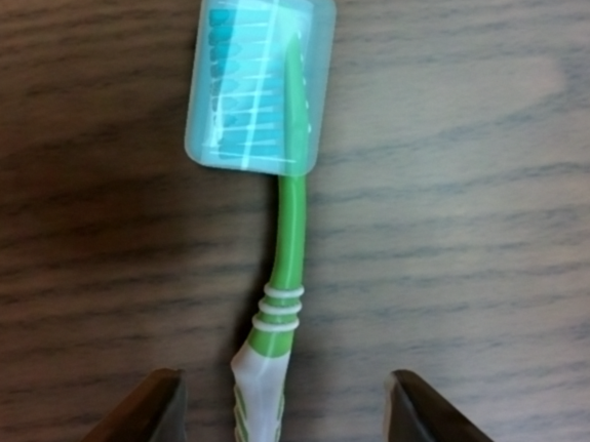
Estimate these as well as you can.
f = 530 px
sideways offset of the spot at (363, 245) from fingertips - right: 19mm
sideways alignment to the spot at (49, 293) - left: 51mm
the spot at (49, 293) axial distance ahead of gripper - 31mm
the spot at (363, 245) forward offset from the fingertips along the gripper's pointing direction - 35mm
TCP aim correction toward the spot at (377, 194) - right: 22mm; up: 24mm
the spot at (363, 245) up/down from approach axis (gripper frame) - up: 13mm
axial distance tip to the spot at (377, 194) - 39mm
